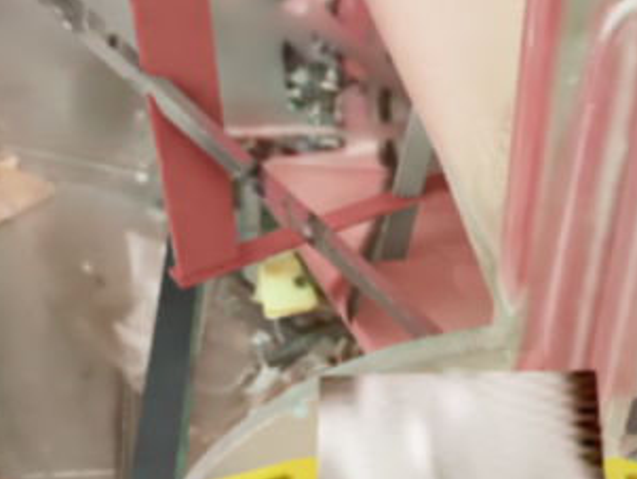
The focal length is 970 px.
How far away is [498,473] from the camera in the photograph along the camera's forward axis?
11.5cm

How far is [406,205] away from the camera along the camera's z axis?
995 millimetres

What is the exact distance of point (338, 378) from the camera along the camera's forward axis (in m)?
0.124

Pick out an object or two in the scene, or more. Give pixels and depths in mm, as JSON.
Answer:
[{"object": "yellow block", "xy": [279, 277], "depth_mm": 1391}]

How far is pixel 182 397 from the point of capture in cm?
102.5

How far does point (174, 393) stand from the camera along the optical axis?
1031mm

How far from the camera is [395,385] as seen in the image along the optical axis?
0.402 ft

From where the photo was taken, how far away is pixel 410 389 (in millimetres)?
122
